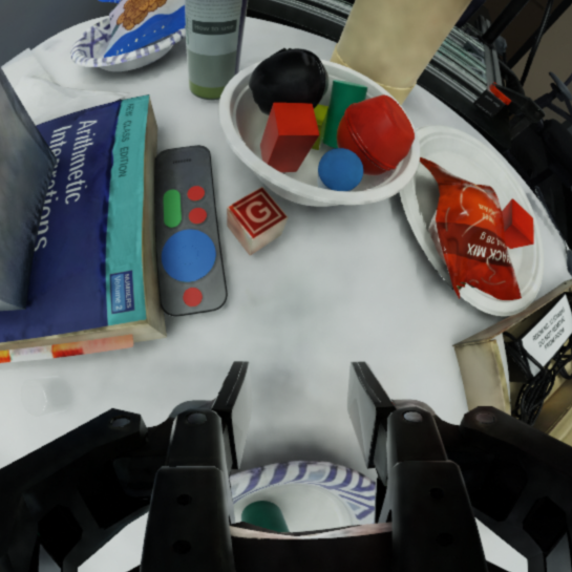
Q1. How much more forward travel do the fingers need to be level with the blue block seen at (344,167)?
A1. 85 millimetres.

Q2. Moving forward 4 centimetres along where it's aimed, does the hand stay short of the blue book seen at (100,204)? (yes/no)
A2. Yes.

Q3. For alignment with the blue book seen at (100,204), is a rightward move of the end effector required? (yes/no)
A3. No.

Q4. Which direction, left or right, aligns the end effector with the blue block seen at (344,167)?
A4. Right.

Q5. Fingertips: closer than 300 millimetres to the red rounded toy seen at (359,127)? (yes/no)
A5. Yes.

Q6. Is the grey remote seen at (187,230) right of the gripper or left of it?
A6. Left.

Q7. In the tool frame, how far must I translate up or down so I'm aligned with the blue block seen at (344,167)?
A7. Up: 103 millimetres.

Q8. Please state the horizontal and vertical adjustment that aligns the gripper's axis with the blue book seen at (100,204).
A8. Left: 125 millimetres and up: 82 millimetres.

